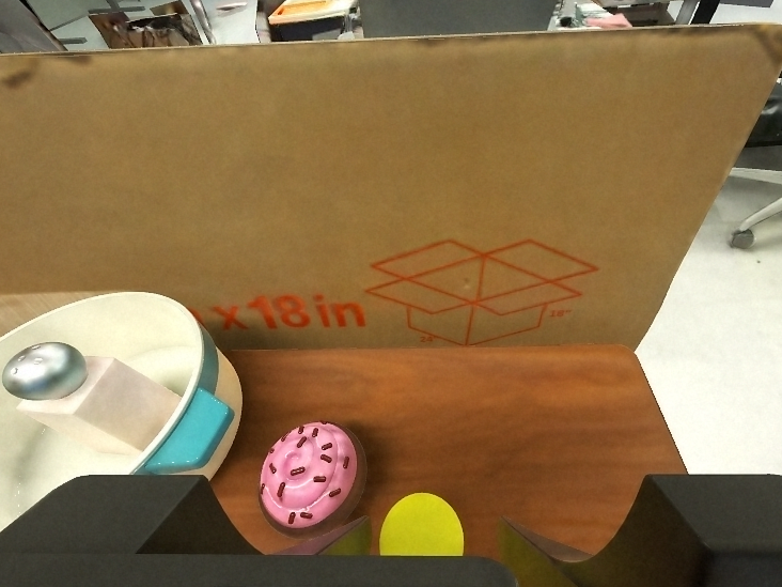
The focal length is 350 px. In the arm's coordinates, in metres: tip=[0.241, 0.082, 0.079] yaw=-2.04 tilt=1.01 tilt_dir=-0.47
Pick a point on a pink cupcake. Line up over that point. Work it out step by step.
Pink cupcake: pixel (311, 469)
Where the gripper would land: (435, 537)
Offset right in the image: about -0.052 m
Offset up in the image: about 0.019 m
Image right, in the arm's axes = (cos(yaw), sin(yaw)) = (cos(-2.04), sin(-2.04)) = (-0.452, -0.892)
Image up, in the arm's axes = (-sin(yaw), cos(yaw)) = (0.892, -0.452)
Move = offset right * image right + offset up * image up = -0.052 * (-0.452, -0.892) + 0.019 * (0.892, -0.452) = (0.040, 0.038) m
New position = tip + move = (0.241, 0.082) + (0.040, 0.038) = (0.281, 0.120) m
Distance to move = sqrt(0.040^2 + 0.038^2) = 0.055 m
Lined up to begin with (within 0.02 m)? 0.055 >= 0.02, so no
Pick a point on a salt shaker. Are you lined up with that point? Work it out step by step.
Salt shaker: pixel (106, 386)
Where the gripper would land: (435, 537)
Offset right in the image: about -0.158 m
Offset up in the image: about 0.055 m
Image right, in the arm's axes = (cos(yaw), sin(yaw)) = (cos(-2.04), sin(-2.04)) = (-0.452, -0.892)
Image up, in the arm's axes = (-sin(yaw), cos(yaw)) = (0.892, -0.452)
Move = offset right * image right + offset up * image up = -0.158 * (-0.452, -0.892) + 0.055 * (0.892, -0.452) = (0.120, 0.116) m
New position = tip + move = (0.241, 0.082) + (0.120, 0.116) = (0.361, 0.198) m
Distance to move = sqrt(0.120^2 + 0.116^2) = 0.167 m
Lined up (within 0.02 m)? 0.167 >= 0.02, so no
